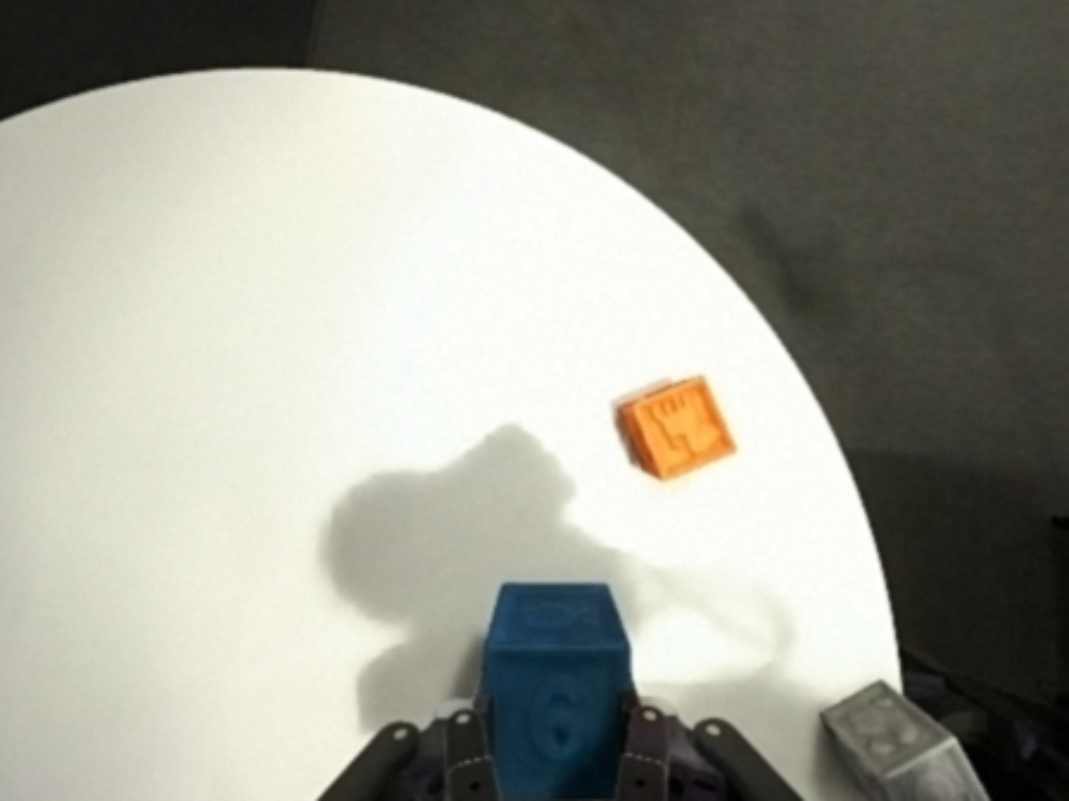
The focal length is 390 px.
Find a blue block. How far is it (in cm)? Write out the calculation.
Position in the image: (585, 664)
Opposite edges: (482, 692), (617, 692)
Span in the image = 617 - 482 = 135 px
Real span ≈ 5.0 cm
Distance = focal length × real span / span in the image = 390 × 5.0 / 135 = 14.4 cm
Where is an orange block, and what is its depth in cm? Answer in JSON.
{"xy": [678, 448], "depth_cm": 25.1}
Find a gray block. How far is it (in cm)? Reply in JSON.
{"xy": [913, 747], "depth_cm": 24.1}
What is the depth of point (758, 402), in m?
0.31
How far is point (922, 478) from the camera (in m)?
1.04
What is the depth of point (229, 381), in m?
0.30
